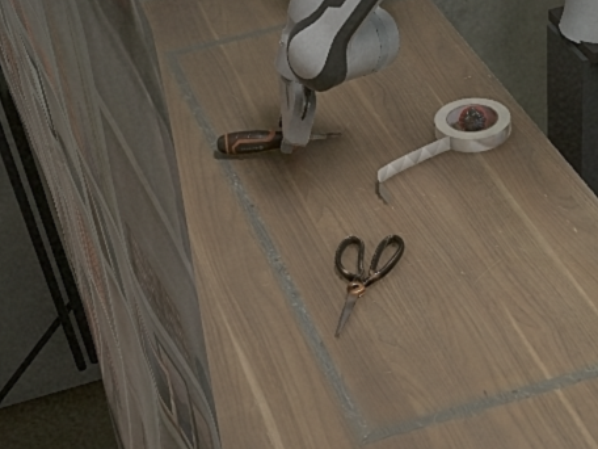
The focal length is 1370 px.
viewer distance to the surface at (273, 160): 7.0 feet.
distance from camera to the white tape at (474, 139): 6.8 feet.
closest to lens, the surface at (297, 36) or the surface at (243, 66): The surface at (297, 36).
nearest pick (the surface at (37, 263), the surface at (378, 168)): The surface at (378, 168).
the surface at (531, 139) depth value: 6.9 feet.
